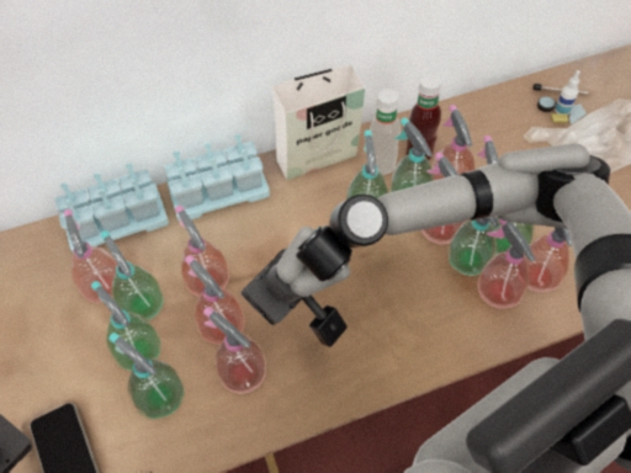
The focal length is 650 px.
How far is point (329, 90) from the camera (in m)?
1.30
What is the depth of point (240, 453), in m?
1.08
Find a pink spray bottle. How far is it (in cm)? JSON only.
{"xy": [236, 375], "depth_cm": 107.5}
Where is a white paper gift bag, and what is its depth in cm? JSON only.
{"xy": [324, 96], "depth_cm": 131.4}
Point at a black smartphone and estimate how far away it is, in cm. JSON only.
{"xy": [61, 436], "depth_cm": 109.0}
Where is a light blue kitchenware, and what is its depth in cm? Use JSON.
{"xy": [132, 200], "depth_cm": 129.5}
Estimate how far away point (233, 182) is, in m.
1.39
